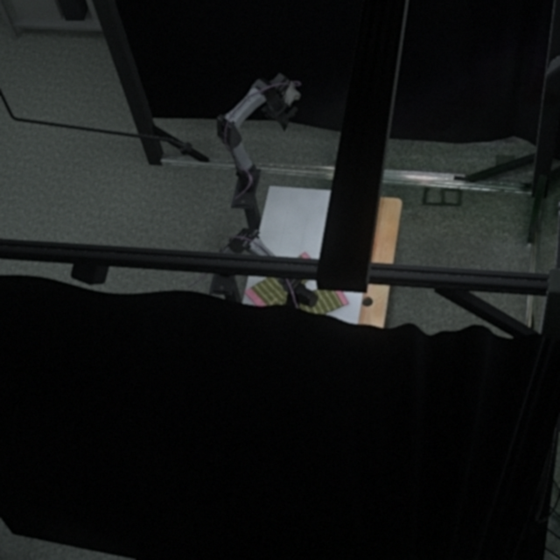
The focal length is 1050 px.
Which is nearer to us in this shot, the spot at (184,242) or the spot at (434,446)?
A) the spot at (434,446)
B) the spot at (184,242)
A
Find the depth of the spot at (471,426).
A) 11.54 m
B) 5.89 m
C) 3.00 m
C
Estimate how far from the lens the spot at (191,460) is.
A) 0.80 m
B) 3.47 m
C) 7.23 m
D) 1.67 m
B
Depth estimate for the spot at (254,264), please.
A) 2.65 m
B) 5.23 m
A
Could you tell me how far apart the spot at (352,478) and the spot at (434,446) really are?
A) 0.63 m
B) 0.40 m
B
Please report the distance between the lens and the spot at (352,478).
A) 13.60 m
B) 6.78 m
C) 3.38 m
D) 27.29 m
C
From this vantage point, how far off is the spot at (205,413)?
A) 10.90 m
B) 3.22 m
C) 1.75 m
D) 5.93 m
B
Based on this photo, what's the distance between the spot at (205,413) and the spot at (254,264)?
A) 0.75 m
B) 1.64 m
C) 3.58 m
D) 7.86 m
A
